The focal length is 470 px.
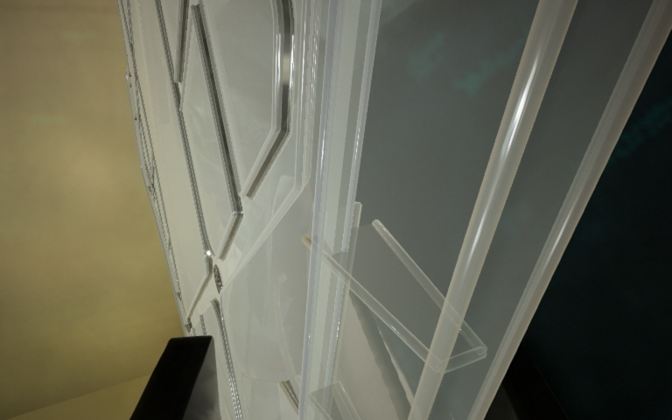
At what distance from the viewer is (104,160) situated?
116.5 cm

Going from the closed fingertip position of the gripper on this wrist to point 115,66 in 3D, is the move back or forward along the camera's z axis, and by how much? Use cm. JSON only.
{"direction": "forward", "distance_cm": 92.0}

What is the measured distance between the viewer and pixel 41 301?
1429 mm

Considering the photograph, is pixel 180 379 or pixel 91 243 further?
pixel 91 243

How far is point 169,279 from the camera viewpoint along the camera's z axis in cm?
163.1

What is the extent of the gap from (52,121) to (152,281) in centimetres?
71.2

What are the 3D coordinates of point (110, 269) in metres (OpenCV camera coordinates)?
(-0.697, 0.185, 1.463)

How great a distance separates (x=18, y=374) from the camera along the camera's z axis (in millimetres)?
1642

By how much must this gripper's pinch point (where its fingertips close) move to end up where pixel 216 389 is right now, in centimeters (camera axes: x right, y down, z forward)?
(-2.3, 0.0, -0.5)

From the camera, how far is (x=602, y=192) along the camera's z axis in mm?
83

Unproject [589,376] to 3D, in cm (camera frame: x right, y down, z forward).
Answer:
(4.2, 2.7, 7.8)

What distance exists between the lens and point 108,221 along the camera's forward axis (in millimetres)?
1315

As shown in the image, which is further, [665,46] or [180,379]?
[665,46]

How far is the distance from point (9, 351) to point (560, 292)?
187.0cm

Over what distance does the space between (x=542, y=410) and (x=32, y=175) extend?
1282 millimetres

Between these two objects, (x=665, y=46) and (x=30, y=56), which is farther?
(x=30, y=56)

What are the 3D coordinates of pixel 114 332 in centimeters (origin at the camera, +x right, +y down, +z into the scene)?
(-80.5, 44.6, 171.6)

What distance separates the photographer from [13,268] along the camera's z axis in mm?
1285

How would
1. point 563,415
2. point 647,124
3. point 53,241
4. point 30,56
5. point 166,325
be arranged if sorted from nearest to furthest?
point 563,415
point 647,124
point 30,56
point 53,241
point 166,325

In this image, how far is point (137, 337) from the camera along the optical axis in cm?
180.6

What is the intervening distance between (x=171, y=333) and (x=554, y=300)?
6.570ft

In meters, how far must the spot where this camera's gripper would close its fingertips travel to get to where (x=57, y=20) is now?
1.04

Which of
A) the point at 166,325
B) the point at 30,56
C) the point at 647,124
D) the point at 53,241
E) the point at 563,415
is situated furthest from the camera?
the point at 166,325

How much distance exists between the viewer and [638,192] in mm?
83

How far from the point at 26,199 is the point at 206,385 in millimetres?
1298

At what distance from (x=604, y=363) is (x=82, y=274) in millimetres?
1576

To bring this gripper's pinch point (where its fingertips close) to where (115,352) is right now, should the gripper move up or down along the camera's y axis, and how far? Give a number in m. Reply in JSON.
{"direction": "down", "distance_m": 0.514}
